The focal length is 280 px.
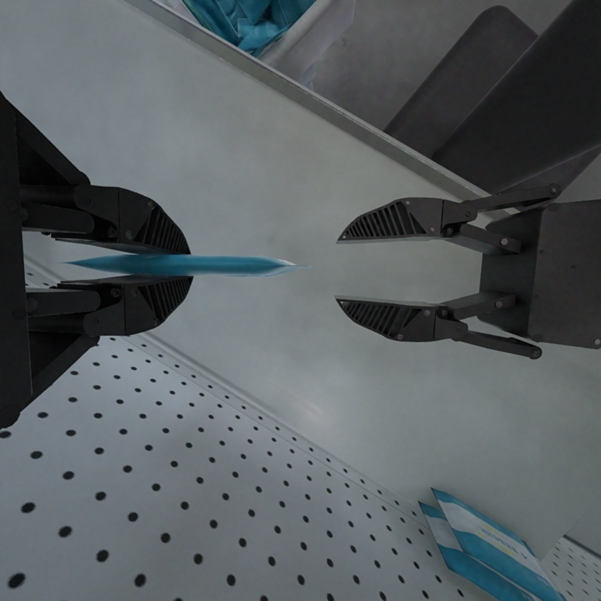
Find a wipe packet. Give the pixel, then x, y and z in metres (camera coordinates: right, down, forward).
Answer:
(499, 556), at (0.195, 0.252, 0.276)

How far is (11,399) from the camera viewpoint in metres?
0.064

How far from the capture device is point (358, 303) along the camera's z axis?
183 millimetres

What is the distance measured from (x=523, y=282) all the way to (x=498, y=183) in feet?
1.973

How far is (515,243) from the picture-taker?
16.4 cm

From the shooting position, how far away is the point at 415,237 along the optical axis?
17.3 centimetres

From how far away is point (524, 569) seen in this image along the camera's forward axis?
11.06 inches

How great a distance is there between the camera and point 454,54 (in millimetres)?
715

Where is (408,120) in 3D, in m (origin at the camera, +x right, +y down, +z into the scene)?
(0.282, -0.471, 0.734)

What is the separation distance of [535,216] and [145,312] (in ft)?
0.683

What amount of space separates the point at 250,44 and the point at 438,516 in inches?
30.13

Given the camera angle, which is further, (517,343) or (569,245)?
(517,343)

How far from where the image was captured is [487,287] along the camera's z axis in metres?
0.196

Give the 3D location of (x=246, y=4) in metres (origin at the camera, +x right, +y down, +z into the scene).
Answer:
(-0.095, -0.523, 0.496)

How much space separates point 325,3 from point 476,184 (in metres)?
0.484

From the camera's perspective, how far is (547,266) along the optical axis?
152 mm

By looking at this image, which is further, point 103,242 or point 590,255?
point 590,255

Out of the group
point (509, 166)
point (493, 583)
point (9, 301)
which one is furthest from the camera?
point (509, 166)
